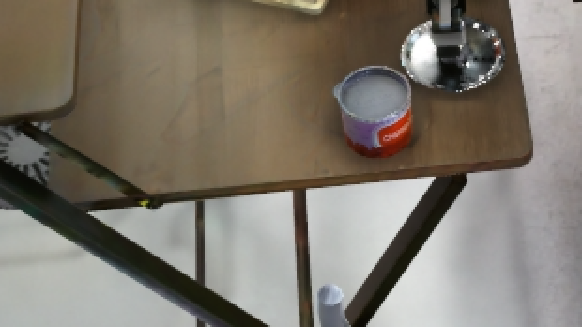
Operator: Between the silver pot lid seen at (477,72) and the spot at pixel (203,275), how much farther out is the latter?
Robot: 0.72 m
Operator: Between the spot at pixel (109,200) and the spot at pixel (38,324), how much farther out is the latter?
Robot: 0.79 m
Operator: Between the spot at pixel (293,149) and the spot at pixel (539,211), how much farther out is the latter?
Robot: 0.82 m
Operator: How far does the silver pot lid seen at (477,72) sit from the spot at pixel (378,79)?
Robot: 0.10 m
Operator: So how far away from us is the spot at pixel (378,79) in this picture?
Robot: 1.62 m
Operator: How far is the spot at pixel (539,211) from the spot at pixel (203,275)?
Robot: 0.48 m
